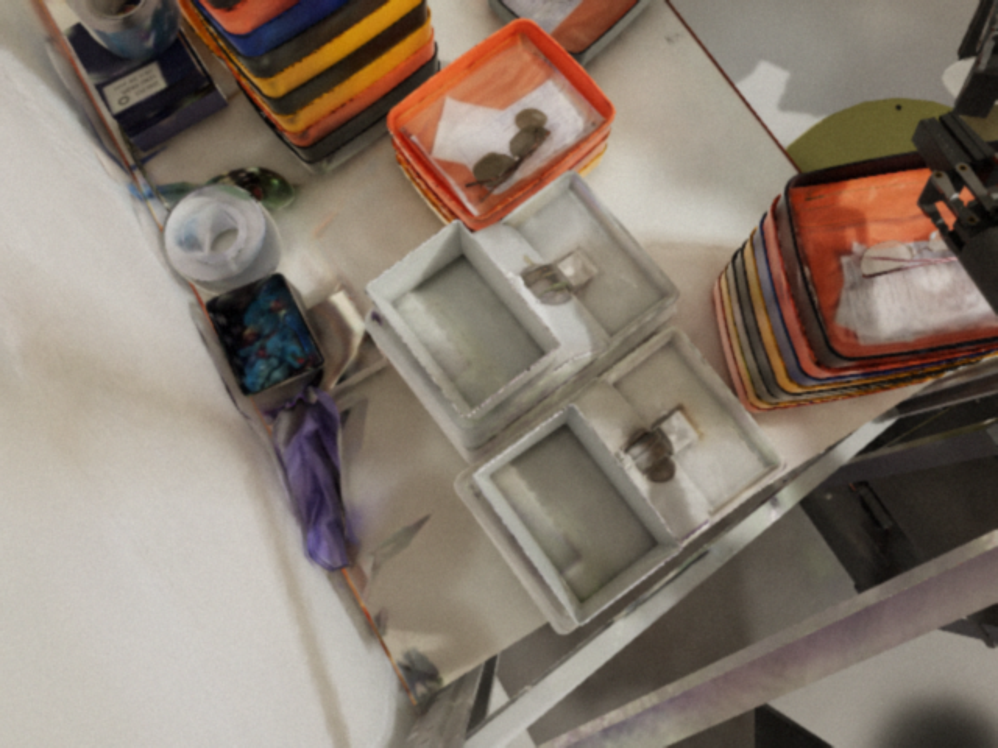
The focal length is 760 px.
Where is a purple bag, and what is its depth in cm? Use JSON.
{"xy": [311, 443], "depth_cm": 87.8}
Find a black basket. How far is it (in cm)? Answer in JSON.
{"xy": [270, 285], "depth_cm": 91.4}
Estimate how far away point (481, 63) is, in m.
0.935
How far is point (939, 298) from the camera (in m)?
0.684
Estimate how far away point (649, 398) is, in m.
0.821
